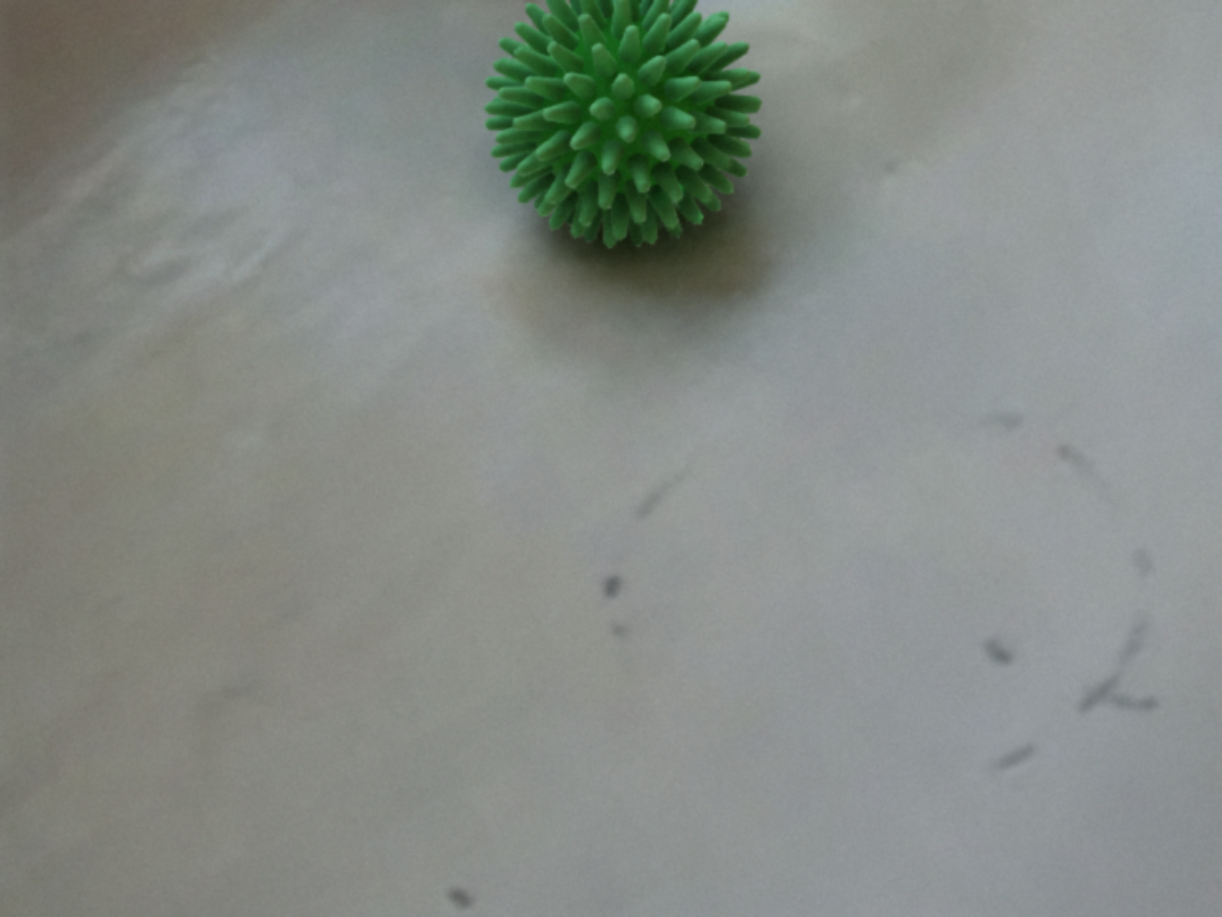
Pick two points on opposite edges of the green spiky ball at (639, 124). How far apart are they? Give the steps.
Real span: about 4.2 cm
Edges: (483, 124), (753, 124)
Span in pixels = 753 - 483 = 270 px
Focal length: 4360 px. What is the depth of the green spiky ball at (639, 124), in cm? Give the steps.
Depth = focal length * real span / span in pixels = 4360 * 4.2 / 270 = 67.8 cm
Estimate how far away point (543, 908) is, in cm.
56.8
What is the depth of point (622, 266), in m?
0.656
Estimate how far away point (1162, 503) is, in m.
0.614
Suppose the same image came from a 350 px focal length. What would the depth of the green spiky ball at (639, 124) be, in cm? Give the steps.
Depth = focal length * real span / span in pixels = 350 * 4.2 / 270 = 5.4 cm
